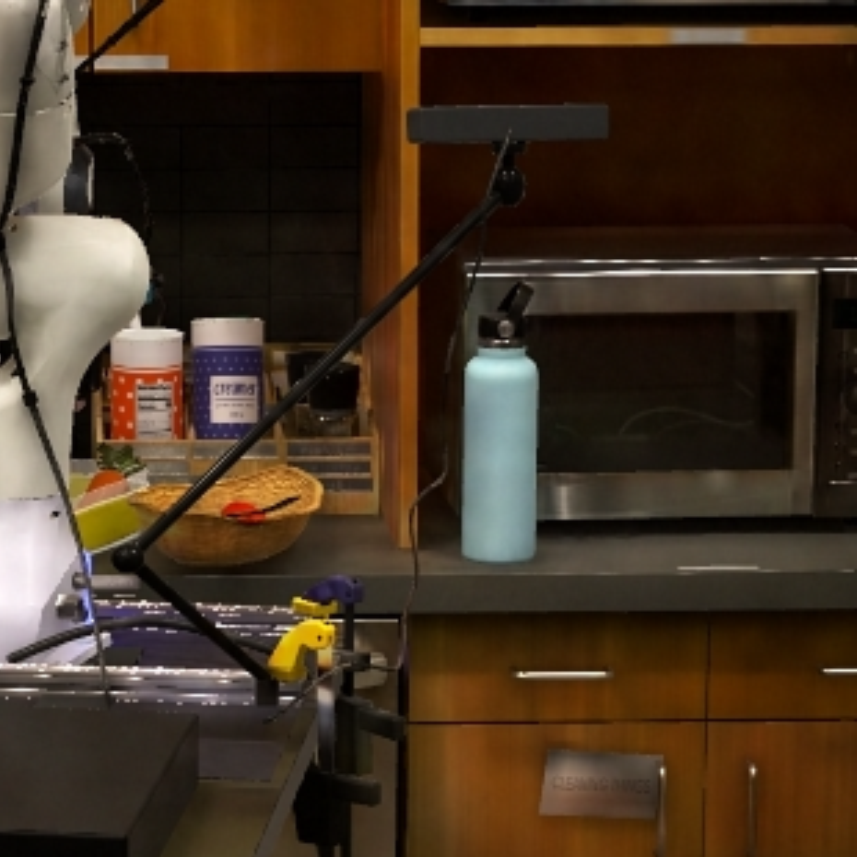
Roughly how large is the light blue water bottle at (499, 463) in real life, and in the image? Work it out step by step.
Actual span ≈ 22.1 cm
Edges: (498, 563), (502, 340)
Apparent span = √((502 − 498)² + (563 − 340)²) = 223 px
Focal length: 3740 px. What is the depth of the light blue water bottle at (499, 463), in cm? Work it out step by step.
Depth = focal length × actual span ÷ apparent span = 3740 × 22.1 ÷ 223 = 370.6 cm
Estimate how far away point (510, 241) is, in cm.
395.1
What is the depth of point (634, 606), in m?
3.68
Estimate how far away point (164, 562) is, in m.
3.73
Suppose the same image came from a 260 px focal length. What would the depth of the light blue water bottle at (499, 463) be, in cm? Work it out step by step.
Depth = focal length × actual span ÷ apparent span = 260 × 22.1 ÷ 223 = 25.8 cm
